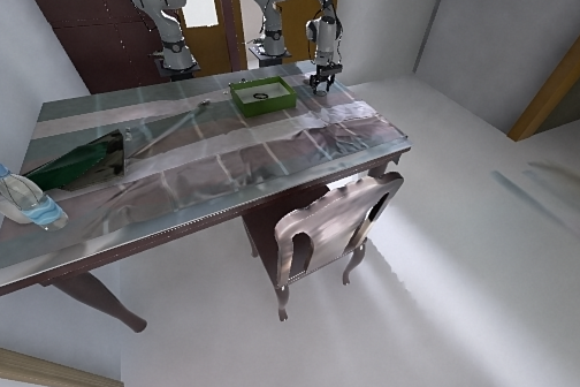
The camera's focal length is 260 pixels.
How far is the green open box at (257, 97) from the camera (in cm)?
130.4
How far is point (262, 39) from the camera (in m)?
1.74
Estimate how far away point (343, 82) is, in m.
3.10
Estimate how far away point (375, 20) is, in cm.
275.1
